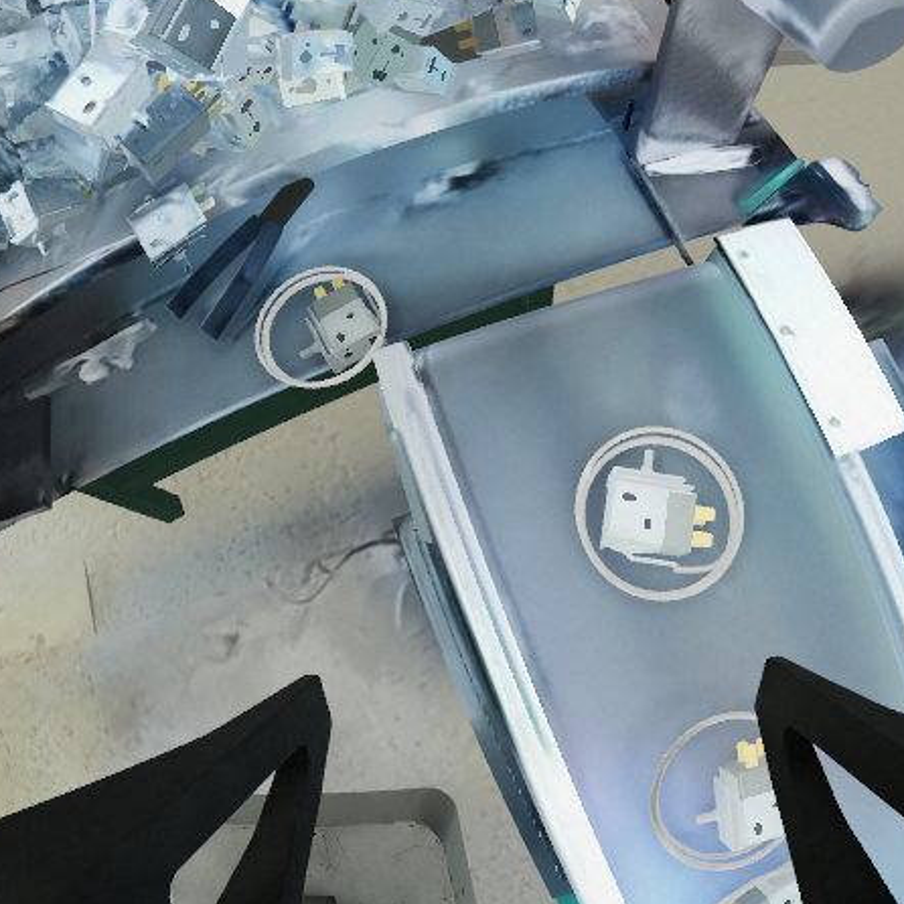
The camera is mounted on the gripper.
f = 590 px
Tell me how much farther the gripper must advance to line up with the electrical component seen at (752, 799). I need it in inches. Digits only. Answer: 3.1
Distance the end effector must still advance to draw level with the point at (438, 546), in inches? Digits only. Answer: 6.6
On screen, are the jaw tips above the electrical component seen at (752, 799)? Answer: yes
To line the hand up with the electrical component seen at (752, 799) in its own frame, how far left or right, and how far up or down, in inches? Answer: 4.1 right, then 6.1 down
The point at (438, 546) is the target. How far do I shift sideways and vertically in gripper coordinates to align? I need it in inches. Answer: 1.8 left, then 2.2 down
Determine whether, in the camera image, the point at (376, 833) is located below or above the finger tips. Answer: below
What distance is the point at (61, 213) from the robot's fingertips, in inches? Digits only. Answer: 15.6
